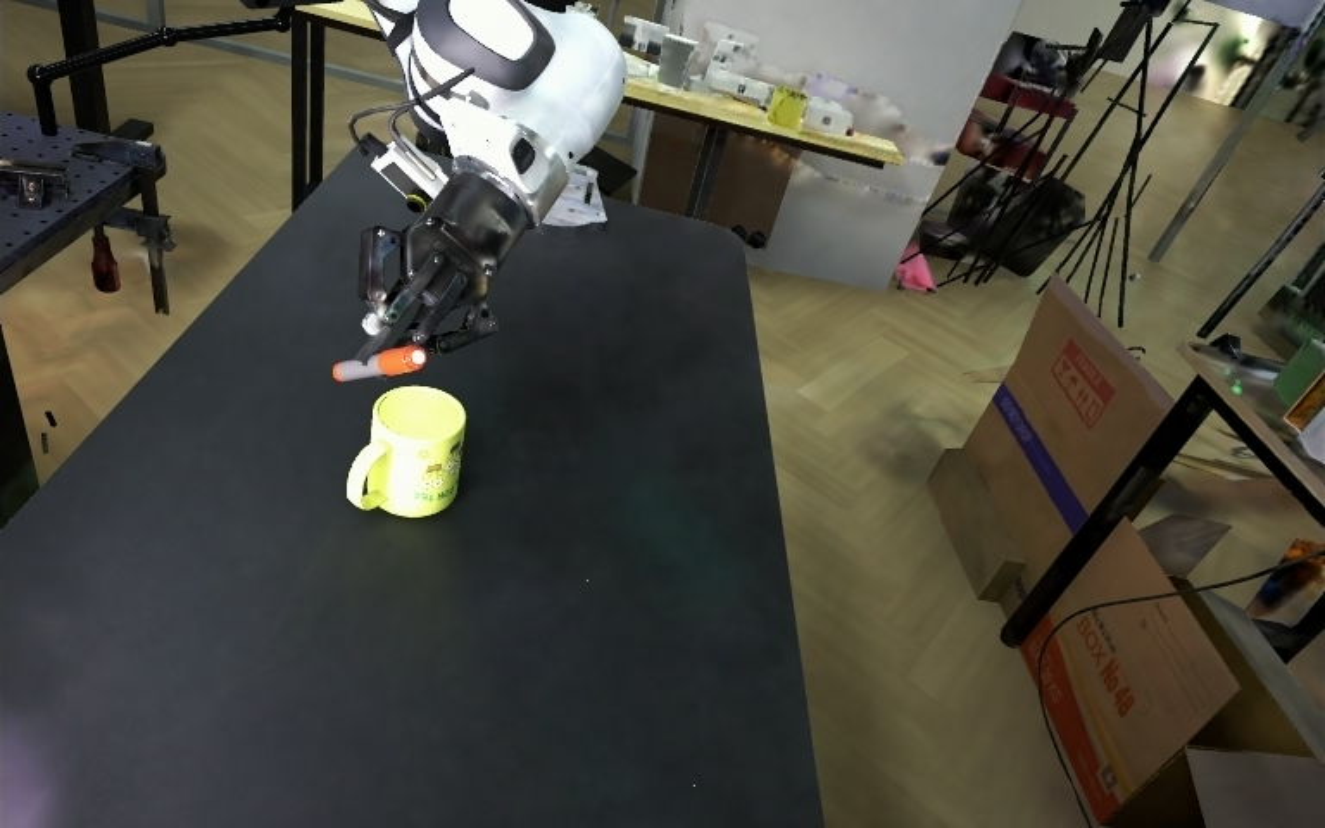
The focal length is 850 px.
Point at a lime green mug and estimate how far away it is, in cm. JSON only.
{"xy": [420, 478], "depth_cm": 78.4}
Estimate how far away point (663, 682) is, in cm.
73.6
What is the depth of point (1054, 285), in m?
2.007
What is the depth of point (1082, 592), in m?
1.755
